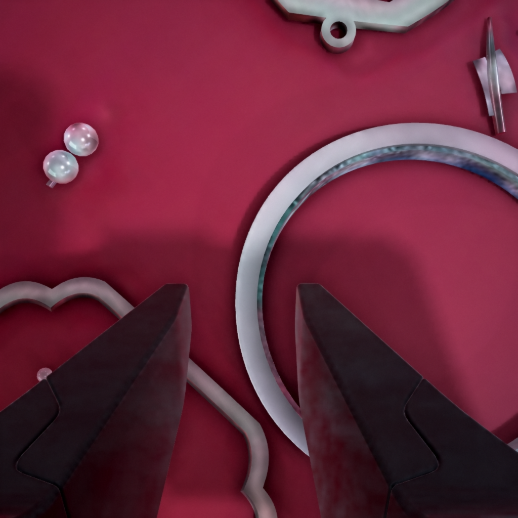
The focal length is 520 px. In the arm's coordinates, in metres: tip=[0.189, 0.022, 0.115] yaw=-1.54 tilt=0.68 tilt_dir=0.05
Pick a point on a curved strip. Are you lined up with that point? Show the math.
Curved strip: at (482, 74)
Spot straight below the gripper: (247, 317)
Error right in the picture: about 0.061 m
Error up in the picture: about 0.064 m
Picture right, in the arm's axes = (cos(yaw), sin(yaw)) = (cos(-1.54), sin(-1.54)) = (0.031, -1.000)
Picture up, in the arm's axes = (-sin(yaw), cos(yaw)) = (1.000, 0.031)
Move = error right * picture right + error up * picture up = 0.061 * (0.031, -1.000) + 0.064 * (1.000, 0.031) = (0.066, -0.059) m
Target = tip + move = (0.189, 0.022) + (0.066, -0.059) = (0.255, -0.037) m
Length of the move = sqrt(0.066^2 + (-0.059)^2) = 0.089 m
Lined up (within 0.02 m)? 0.089 >= 0.02, so no
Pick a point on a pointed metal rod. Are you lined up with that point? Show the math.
Pointed metal rod: at (492, 66)
Spot straight below the gripper: (247, 317)
Error right in the picture: about 0.063 m
Error up in the picture: about 0.066 m
Picture right, in the arm's axes = (cos(yaw), sin(yaw)) = (cos(-1.54), sin(-1.54)) = (0.031, -1.000)
Picture up, in the arm's axes = (-sin(yaw), cos(yaw)) = (1.000, 0.031)
Move = error right * picture right + error up * picture up = 0.063 * (0.031, -1.000) + 0.066 * (1.000, 0.031) = (0.068, -0.061) m
Target = tip + move = (0.189, 0.022) + (0.068, -0.061) = (0.257, -0.039) m
Length of the move = sqrt(0.068^2 + (-0.061)^2) = 0.091 m
Lined up (within 0.02 m)? 0.091 >= 0.02, so no
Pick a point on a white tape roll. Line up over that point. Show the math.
White tape roll: at (317, 171)
Spot straight below the gripper: (247, 317)
Error right in the picture: about 0.017 m
Error up in the picture: about 0.036 m
Picture right, in the arm's axes = (cos(yaw), sin(yaw)) = (cos(-1.54), sin(-1.54)) = (0.031, -1.000)
Picture up, in the arm's axes = (-sin(yaw), cos(yaw)) = (1.000, 0.031)
Move = error right * picture right + error up * picture up = 0.017 * (0.031, -1.000) + 0.036 * (1.000, 0.031) = (0.037, -0.016) m
Target = tip + move = (0.189, 0.022) + (0.037, -0.016) = (0.226, 0.006) m
Length of the move = sqrt(0.037^2 + (-0.016)^2) = 0.040 m
Lined up before the move (within 0.02 m)? 0.040 >= 0.02, so no
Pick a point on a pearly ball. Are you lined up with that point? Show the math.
Pearly ball: at (66, 167)
Spot straight below the gripper: (247, 317)
Error right in the picture: about -0.045 m
Error up in the picture: about 0.036 m
Picture right, in the arm's axes = (cos(yaw), sin(yaw)) = (cos(-1.54), sin(-1.54)) = (0.031, -1.000)
Picture up, in the arm's axes = (-sin(yaw), cos(yaw)) = (1.000, 0.031)
Move = error right * picture right + error up * picture up = -0.045 * (0.031, -1.000) + 0.036 * (1.000, 0.031) = (0.035, 0.046) m
Target = tip + move = (0.189, 0.022) + (0.035, 0.046) = (0.224, 0.068) m
Length of the move = sqrt(0.035^2 + 0.046^2) = 0.058 m
Lined up (within 0.02 m)? 0.058 >= 0.02, so no
